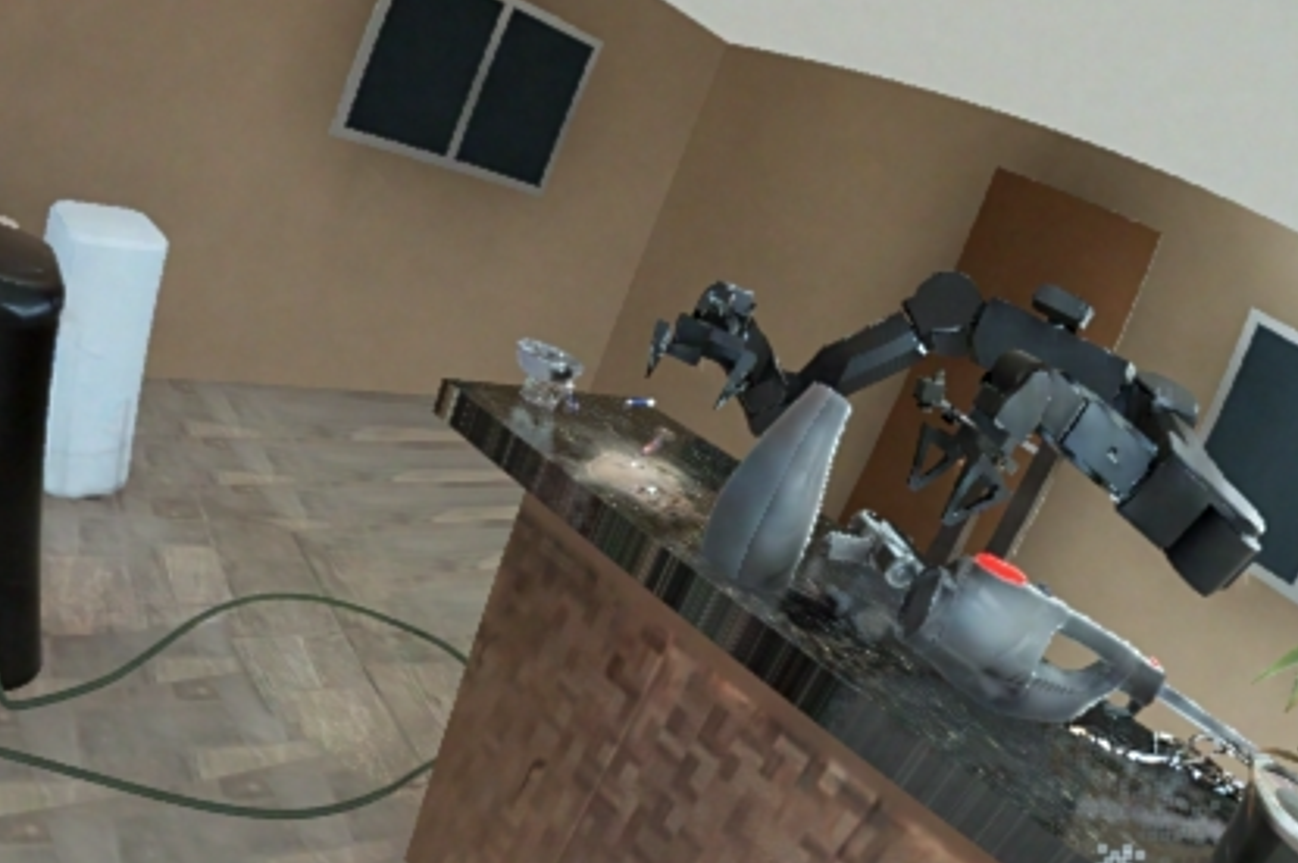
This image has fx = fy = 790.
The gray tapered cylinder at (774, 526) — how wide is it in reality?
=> about 8.1 cm
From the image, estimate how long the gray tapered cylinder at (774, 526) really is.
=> about 20.2 cm
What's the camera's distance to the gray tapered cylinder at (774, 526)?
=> about 70.5 cm
